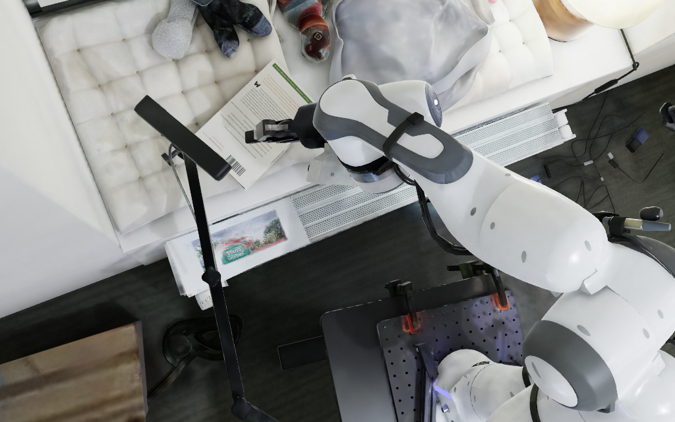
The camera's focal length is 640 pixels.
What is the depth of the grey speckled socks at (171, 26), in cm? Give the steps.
True size: about 6.1 cm
Edge pixels: (159, 23), (191, 32)
Size in pixels = sqrt((191 - 159)^2 + (32 - 23)^2) = 33 px
Depth = focal length * true size / size in pixels = 640 * 6.1 / 33 = 118.3 cm
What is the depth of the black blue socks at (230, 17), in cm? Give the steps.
True size: about 9.6 cm
Edge pixels: (211, 29), (252, 4)
Size in pixels = sqrt((252 - 211)^2 + (29 - 4)^2) = 48 px
Depth = focal length * true size / size in pixels = 640 * 9.6 / 48 = 128.0 cm
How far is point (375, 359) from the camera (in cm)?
128.3
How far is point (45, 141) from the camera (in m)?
0.717
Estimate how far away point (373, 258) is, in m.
2.084
